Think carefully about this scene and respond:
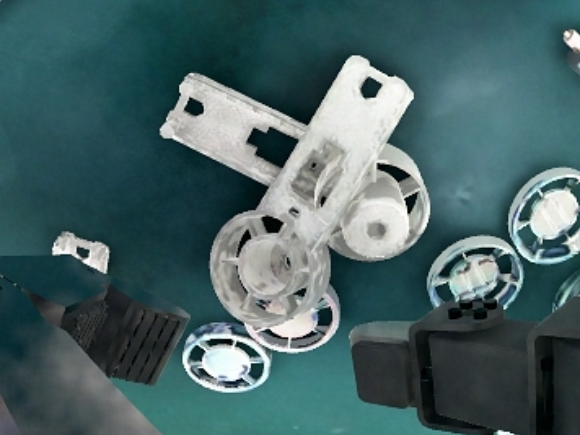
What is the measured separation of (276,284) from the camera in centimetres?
18.6

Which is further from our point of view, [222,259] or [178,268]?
[178,268]

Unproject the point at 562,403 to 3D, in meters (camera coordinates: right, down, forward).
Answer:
(0.063, 0.042, 0.100)

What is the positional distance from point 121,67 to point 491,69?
12.3 centimetres

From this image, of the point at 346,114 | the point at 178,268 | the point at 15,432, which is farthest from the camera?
the point at 178,268

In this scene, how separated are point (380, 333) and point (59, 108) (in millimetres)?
132

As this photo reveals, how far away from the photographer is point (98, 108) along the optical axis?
0.167 meters

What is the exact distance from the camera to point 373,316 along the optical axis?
0.694 ft

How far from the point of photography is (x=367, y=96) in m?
0.164

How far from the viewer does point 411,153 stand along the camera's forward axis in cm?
17.4

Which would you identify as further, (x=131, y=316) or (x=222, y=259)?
(x=222, y=259)

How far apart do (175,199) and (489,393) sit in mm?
126

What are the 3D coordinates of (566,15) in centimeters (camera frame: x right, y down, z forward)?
(9.4, -6.6, 14.6)

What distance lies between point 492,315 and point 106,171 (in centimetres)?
13.8

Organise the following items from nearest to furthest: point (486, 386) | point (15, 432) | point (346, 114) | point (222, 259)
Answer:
point (15, 432) → point (486, 386) → point (346, 114) → point (222, 259)

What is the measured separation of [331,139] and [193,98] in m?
0.049

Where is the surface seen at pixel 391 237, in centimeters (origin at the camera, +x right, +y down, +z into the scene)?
(3.2, 0.6, 15.8)

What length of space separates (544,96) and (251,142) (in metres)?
0.104

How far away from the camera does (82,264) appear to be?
126 mm

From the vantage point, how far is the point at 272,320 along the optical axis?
17.0 cm

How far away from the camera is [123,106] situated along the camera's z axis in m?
0.166

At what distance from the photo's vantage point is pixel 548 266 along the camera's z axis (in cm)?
19.7

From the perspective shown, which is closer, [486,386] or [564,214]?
[486,386]
